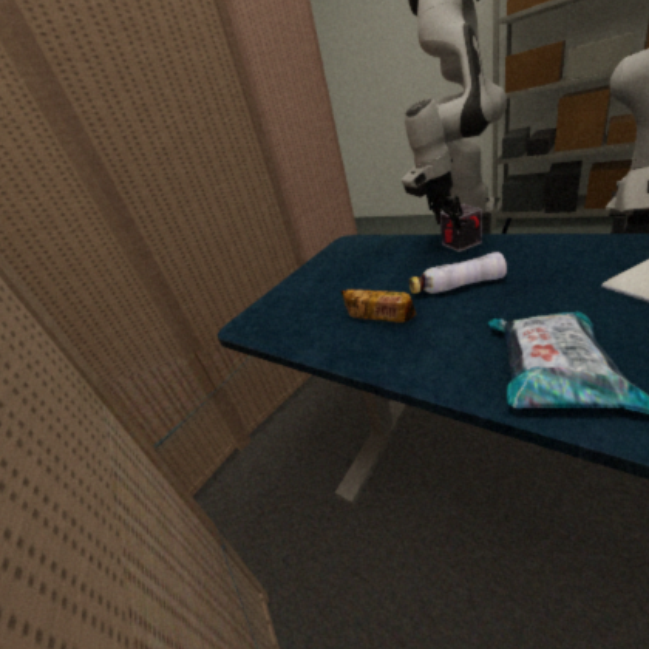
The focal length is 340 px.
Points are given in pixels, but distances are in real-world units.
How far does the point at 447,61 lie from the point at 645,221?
80.7cm

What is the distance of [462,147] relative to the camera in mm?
1054

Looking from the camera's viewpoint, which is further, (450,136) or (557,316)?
(450,136)

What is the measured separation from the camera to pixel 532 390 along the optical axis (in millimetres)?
504

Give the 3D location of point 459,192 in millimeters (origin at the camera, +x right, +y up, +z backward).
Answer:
(489, 462, -1135)

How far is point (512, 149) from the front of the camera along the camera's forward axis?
2.334 meters

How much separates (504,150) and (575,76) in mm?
533

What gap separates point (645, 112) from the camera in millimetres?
779

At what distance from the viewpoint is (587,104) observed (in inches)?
78.56

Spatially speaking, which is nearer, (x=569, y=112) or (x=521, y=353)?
(x=521, y=353)

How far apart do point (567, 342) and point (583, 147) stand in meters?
2.406

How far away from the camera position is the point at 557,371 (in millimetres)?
507

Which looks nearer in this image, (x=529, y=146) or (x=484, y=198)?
(x=484, y=198)

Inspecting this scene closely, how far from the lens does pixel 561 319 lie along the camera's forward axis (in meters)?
0.590

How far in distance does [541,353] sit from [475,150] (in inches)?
32.21

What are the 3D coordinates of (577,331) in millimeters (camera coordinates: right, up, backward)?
(434, -10, -558)

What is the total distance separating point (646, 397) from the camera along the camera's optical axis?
45.0 centimetres
